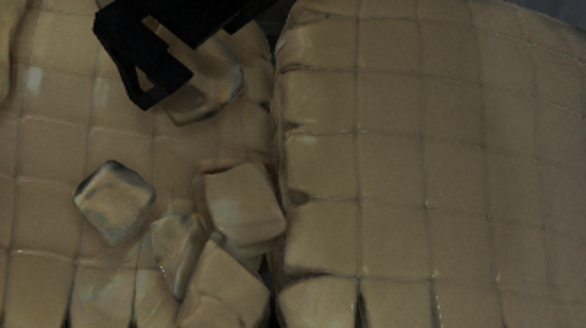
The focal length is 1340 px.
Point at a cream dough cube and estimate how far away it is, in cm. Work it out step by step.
Position in the image: (242, 231)
Endpoints: (227, 169), (252, 255)
Size in the image = √((252 − 227)² + (255 − 169)²) = 90 px
Real size ≈ 5.7 cm
Depth = focal length × real size / size in the image = 1340 × 5.7 / 90 = 84.9 cm
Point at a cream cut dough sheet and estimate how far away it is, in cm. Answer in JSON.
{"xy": [514, 219], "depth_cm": 87.6}
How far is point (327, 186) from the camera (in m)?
0.867
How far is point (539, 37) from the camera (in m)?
0.993
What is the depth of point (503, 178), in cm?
89.2
